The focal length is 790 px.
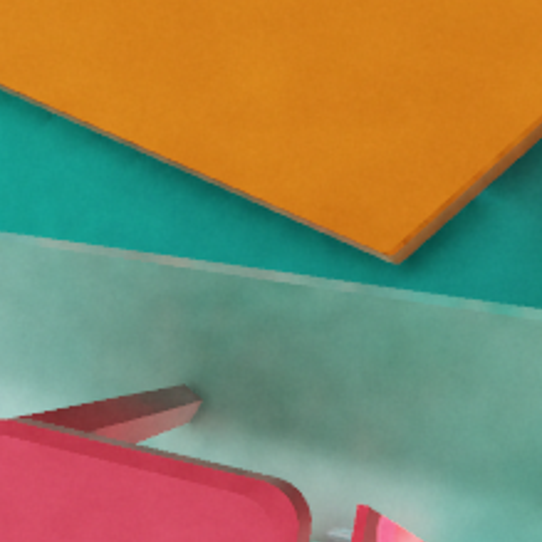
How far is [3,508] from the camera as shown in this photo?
1.756ft

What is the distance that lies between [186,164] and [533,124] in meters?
0.093

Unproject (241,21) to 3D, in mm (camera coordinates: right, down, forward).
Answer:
(-9, -70, 238)

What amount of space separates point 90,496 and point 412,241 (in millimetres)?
374

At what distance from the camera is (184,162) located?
236 mm

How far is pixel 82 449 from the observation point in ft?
1.722

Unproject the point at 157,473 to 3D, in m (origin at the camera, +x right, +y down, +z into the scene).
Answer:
(-0.074, 0.132, 0.500)

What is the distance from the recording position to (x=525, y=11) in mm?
213

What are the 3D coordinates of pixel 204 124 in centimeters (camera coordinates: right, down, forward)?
(-2.0, -4.1, 23.6)

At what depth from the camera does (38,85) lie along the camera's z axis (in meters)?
0.257

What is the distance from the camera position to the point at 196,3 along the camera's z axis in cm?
24.4

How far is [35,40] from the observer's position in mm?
260

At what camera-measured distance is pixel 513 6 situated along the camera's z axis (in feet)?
0.704

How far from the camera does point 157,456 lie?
0.511 meters

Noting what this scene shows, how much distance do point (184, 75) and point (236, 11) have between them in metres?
0.023
